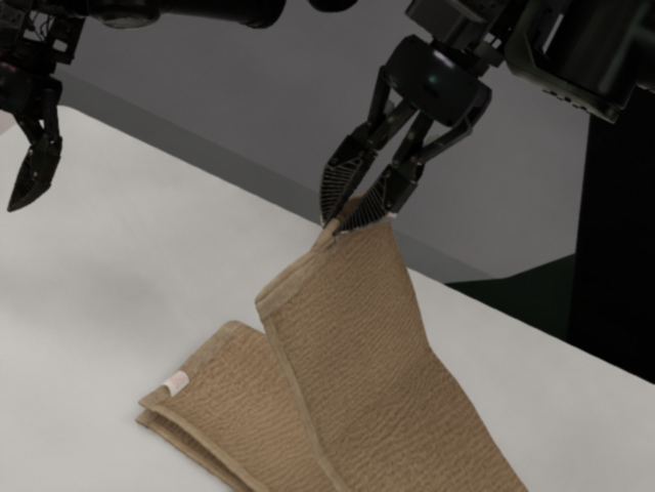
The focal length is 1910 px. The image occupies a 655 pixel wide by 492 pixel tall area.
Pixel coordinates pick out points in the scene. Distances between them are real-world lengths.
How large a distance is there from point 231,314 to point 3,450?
0.296m

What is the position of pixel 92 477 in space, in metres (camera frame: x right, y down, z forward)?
(-0.234, 0.230, 1.905)

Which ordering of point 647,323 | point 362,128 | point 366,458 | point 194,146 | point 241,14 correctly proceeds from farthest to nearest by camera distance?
point 194,146 > point 647,323 > point 241,14 > point 366,458 > point 362,128

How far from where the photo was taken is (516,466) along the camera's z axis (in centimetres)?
191.1

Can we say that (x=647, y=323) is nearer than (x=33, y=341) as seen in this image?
No

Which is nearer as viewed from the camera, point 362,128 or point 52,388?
point 362,128

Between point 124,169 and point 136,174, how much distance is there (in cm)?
1.8

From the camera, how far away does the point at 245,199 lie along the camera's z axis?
221.5 cm

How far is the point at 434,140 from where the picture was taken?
1578 millimetres

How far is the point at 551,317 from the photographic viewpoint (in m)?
2.732

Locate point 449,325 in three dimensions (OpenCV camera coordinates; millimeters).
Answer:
(132, 85, 2059)

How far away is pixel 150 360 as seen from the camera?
202.4cm

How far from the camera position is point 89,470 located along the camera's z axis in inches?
75.24

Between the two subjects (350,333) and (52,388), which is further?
(52,388)

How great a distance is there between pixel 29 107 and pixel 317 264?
0.542 metres

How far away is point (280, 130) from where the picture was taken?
3.533m

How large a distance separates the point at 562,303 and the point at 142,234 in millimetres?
803

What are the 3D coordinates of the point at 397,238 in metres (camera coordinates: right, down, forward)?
(0.121, -0.013, 3.318)

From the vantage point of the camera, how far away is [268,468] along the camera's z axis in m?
1.892

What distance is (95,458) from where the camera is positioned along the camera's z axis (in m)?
1.923

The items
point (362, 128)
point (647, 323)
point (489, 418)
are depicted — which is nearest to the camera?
point (362, 128)

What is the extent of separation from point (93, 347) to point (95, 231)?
187mm

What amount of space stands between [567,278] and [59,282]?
93.6 cm
